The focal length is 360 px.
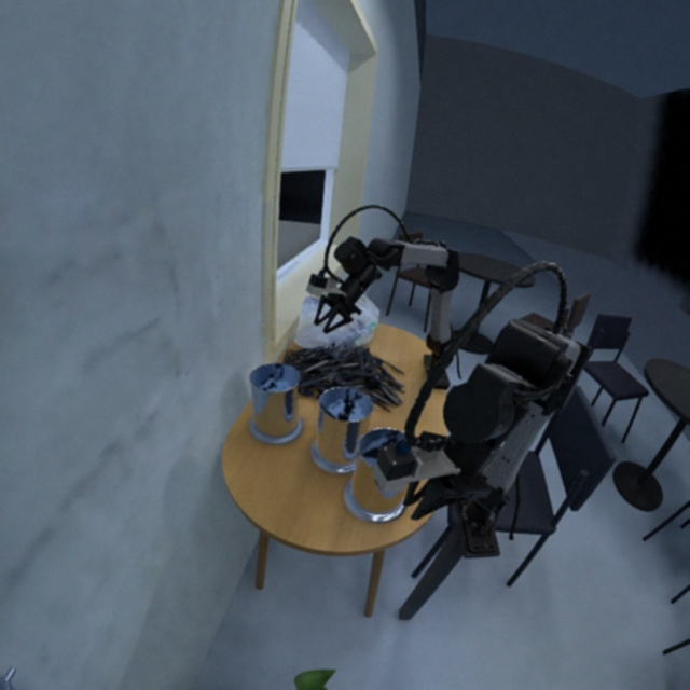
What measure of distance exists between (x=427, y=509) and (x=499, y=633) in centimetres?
121.6

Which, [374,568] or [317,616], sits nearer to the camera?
[374,568]

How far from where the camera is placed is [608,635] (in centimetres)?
87.8

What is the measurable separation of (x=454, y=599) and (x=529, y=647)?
0.406 m

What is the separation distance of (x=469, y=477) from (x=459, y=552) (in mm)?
564

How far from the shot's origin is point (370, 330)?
1.416 metres

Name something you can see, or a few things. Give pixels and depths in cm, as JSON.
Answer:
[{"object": "silver metal container", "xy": [266, 424], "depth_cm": 88.3}]

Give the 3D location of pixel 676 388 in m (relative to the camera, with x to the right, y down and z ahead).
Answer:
(1.794, 0.236, 1.328)

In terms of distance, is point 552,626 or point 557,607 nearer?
point 552,626

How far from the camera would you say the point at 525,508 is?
1068 millimetres

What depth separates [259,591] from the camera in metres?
1.140

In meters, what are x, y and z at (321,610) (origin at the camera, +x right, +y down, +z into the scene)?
(-0.089, 1.017, 1.100)

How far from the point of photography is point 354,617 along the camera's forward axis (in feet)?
3.559

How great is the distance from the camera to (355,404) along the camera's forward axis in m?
0.894

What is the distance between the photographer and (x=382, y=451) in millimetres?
353

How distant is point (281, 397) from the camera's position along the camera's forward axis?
0.843 metres

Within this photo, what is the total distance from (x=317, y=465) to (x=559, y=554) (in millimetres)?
1400

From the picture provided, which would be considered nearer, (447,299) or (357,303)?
(447,299)
